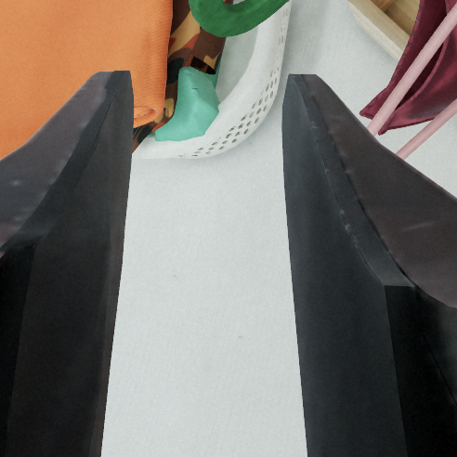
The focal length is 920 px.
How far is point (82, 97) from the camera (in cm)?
13.1
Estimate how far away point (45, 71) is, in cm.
61.3
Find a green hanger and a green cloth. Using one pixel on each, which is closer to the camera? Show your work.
Green hanger: pixel (260, 6), depth: about 29.1 cm
Green cloth: pixel (191, 100), depth: about 59.6 cm
Comparison: 29.1 < 59.6
Closer: green hanger
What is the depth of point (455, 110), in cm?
28.1
